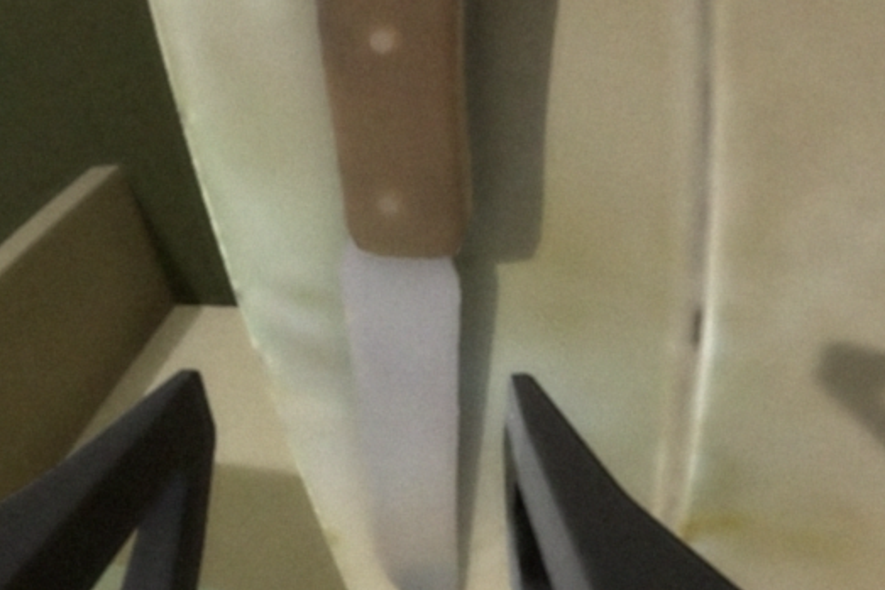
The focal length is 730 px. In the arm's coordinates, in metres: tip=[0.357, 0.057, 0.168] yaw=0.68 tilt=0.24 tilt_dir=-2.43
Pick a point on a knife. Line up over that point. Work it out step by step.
Knife: pixel (408, 159)
Spot straight below the gripper: (473, 135)
Error right in the image ~ -0.012 m
Error up in the image ~ -0.001 m
Image right, in the arm's axes = (cos(yaw), sin(yaw)) = (cos(0.68), sin(0.68)) = (0.778, 0.629)
Image up, in the arm's axes = (-sin(yaw), cos(yaw)) = (-0.629, 0.778)
Move = error right * image right + error up * image up = -0.012 * (0.778, 0.629) + (-0.001) * (-0.629, 0.778) = (-0.009, -0.008) m
Target = tip + move = (0.357, 0.057) + (-0.009, -0.008) = (0.348, 0.049) m
Distance to move = sqrt((-0.009)**2 + (-0.008)**2) = 0.012 m
Lined up before moving (within 0.02 m)? 0.012 < 0.02, so yes
